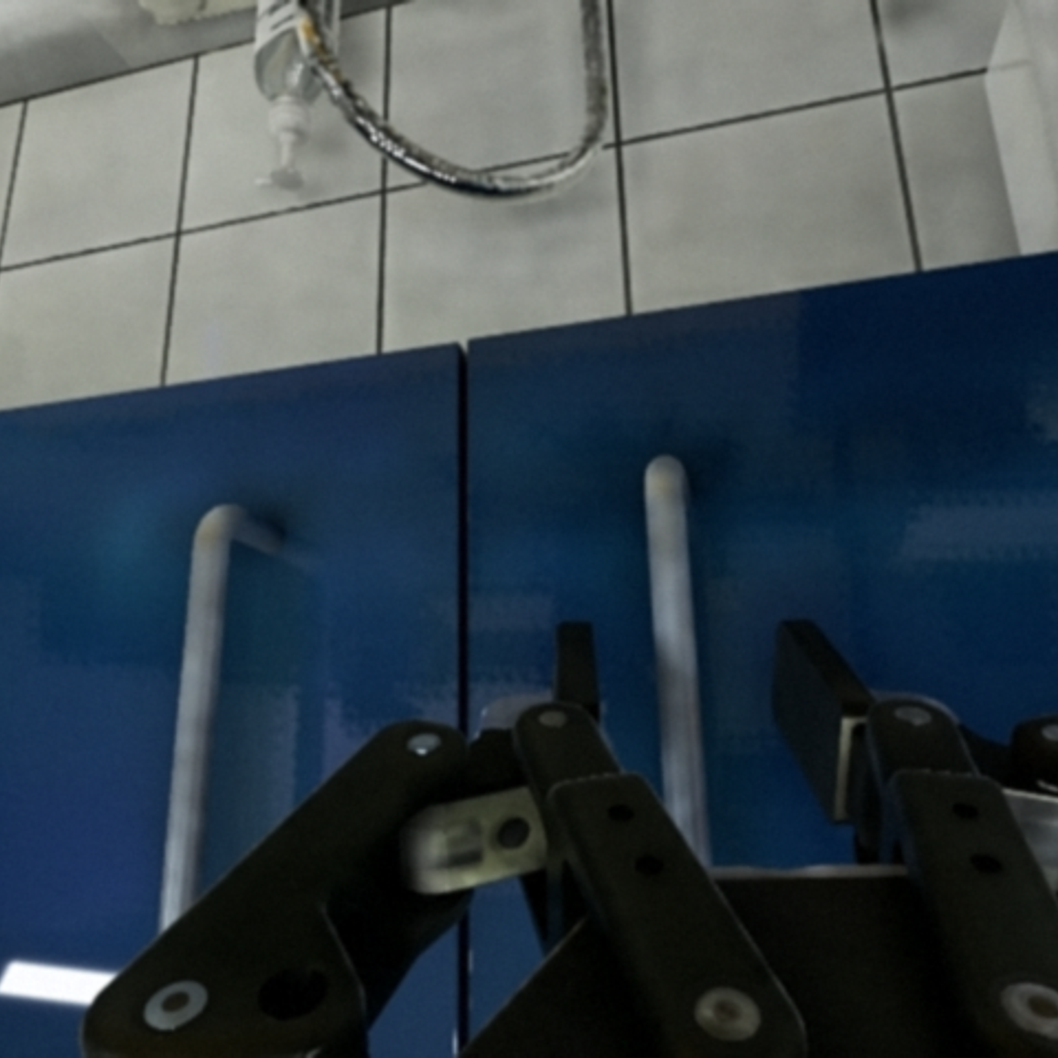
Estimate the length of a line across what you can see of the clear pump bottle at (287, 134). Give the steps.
Actual size: about 7.3 cm
Edges: (279, 187), (294, 97)
Size in pixels = sqrt((294 - 279)^2 + (187 - 97)^2) = 91 px
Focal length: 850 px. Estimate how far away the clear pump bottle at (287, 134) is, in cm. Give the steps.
Depth = focal length * actual size / size in pixels = 850 * 7.3 / 91 = 68.2 cm
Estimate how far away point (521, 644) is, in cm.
20.3
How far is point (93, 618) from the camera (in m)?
0.236
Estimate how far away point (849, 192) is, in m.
0.616
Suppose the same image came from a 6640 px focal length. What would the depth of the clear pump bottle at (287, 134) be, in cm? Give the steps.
Depth = focal length * actual size / size in pixels = 6640 * 7.3 / 91 = 532.7 cm
